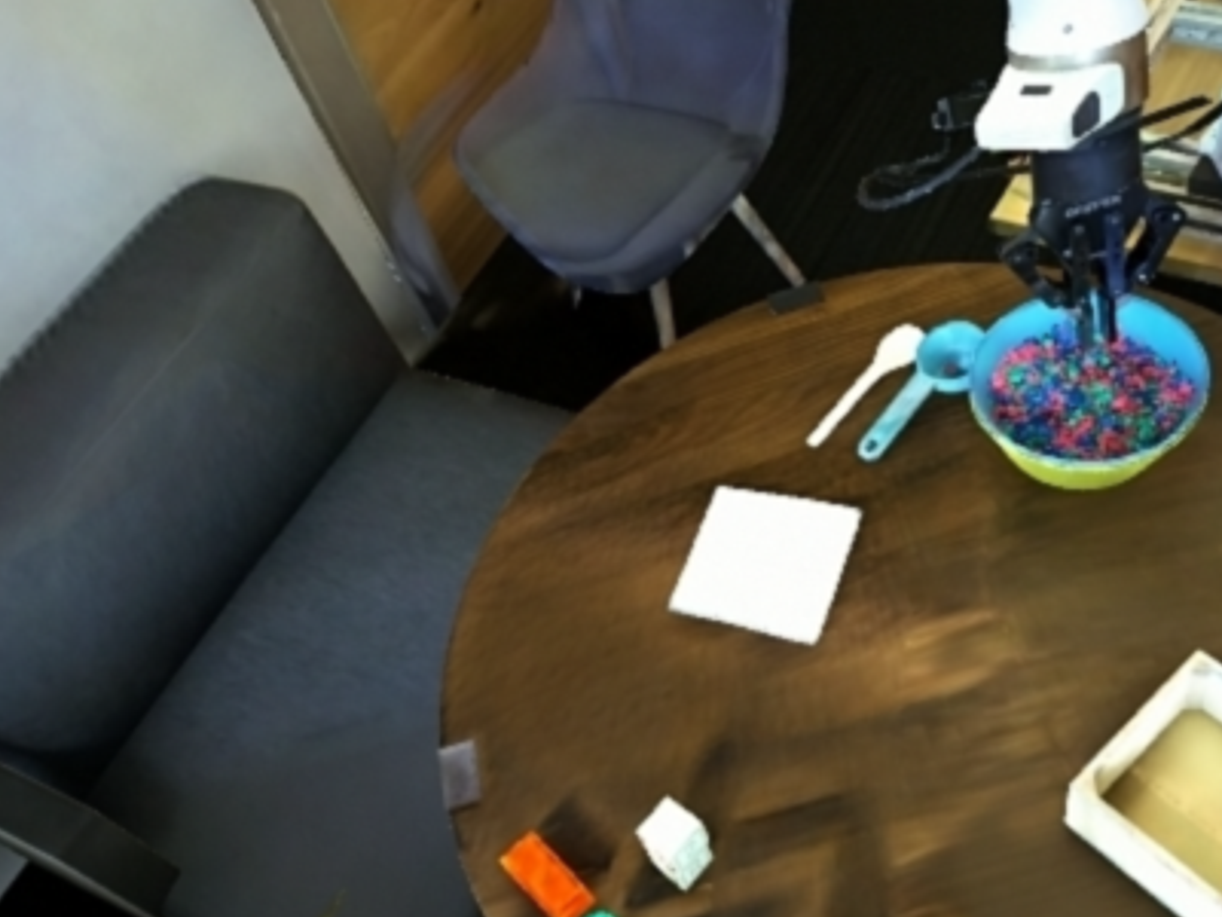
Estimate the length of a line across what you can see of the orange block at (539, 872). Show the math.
Actual span ≈ 6.4 cm
Opposite edges: (515, 846), (580, 915)
Span in pixels = √((580 − 515)² + (915 − 846)²) = 95 px
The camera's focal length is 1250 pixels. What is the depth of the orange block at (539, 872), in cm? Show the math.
Depth = focal length × actual span ÷ span in pixels = 1250 × 6.4 ÷ 95 = 84.2 cm
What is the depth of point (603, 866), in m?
0.877
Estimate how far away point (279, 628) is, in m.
1.883
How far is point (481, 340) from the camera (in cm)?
271.8
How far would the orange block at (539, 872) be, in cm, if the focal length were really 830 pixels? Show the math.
Depth = focal length × actual span ÷ span in pixels = 830 × 6.4 ÷ 95 = 55.9 cm
